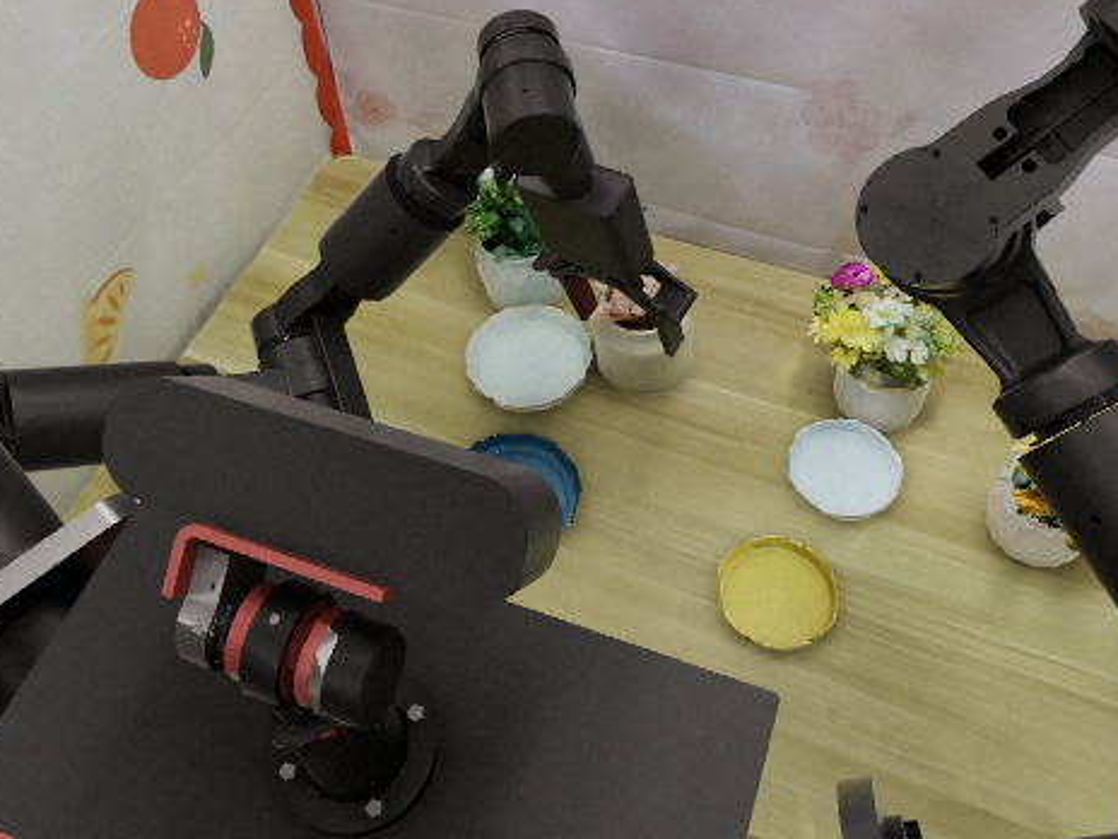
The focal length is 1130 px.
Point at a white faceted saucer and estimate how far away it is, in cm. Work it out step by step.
Location: (507, 358)
Edge pixels: (465, 366), (590, 350)
Apparent span = √((590 - 465)² + (366 - 350)²) = 126 px
Real span ≈ 13.8 cm
Distance from the camera = focal length × real span / apparent span = 1130 × 13.8 / 126 = 123.8 cm
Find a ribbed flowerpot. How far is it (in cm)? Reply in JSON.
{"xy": [883, 382], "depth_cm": 110.1}
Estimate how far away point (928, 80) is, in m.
1.052
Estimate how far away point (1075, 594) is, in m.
1.012
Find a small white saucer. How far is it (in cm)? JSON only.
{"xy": [849, 483], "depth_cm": 110.4}
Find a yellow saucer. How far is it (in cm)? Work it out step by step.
Location: (760, 575)
Edge pixels: (733, 549), (820, 636)
Apparent span = √((820 - 733)² + (636 - 549)²) = 123 px
Real span ≈ 10.7 cm
Distance from the camera = focal length × real span / apparent span = 1130 × 10.7 / 123 = 98.3 cm
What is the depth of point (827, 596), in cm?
103.6
